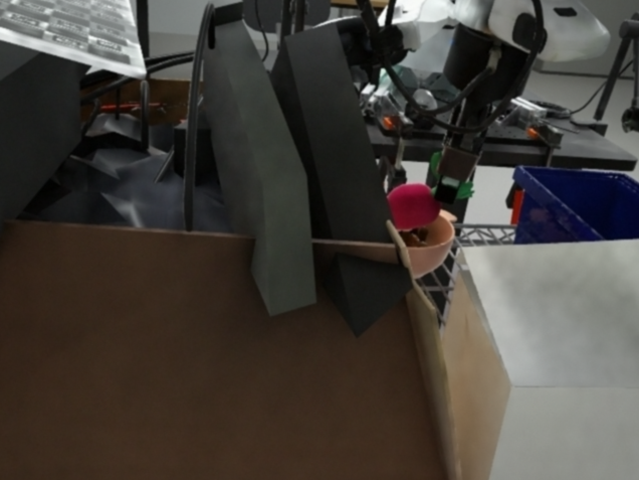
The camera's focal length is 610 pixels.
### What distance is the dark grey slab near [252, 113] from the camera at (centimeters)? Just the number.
32.6

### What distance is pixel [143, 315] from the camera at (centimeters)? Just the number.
32.3

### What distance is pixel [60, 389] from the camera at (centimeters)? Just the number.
34.4

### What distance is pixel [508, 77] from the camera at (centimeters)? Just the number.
52.0

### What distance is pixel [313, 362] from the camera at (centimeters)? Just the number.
34.1

